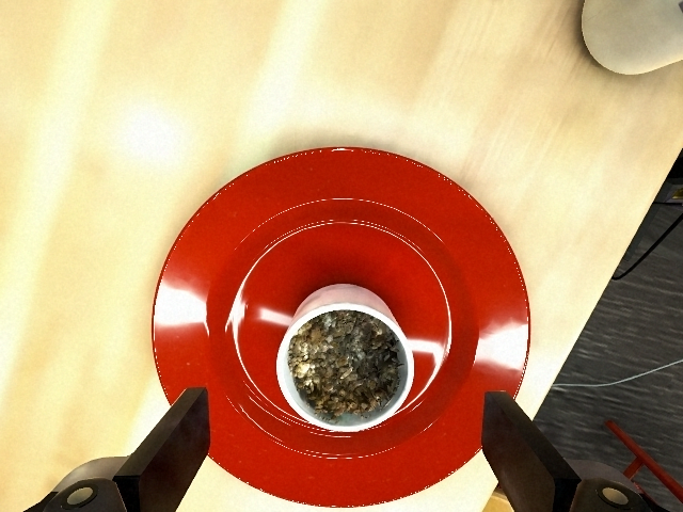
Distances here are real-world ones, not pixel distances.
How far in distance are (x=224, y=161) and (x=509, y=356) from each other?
0.239 metres

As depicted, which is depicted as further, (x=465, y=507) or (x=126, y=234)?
(x=465, y=507)

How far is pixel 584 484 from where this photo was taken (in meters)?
0.073

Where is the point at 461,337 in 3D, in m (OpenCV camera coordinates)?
(0.088, 0.060, 0.273)

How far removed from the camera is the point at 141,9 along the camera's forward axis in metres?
0.244

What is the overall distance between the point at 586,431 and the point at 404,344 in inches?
60.40

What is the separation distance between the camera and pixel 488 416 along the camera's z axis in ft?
0.366

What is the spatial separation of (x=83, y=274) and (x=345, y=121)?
0.218 metres

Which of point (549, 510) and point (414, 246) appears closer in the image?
point (549, 510)

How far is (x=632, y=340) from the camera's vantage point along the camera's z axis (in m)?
1.304

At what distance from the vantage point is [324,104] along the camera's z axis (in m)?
0.253

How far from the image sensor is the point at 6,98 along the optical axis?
253mm

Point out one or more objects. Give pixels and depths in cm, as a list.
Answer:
- small white bowl (322,303): 22.1 cm

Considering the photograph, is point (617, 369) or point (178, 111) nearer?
point (178, 111)

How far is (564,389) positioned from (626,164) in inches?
52.65

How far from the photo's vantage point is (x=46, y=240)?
0.269m

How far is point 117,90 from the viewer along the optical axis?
9.93 inches

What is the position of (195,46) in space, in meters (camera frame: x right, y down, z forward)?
(-0.096, -0.138, 0.247)
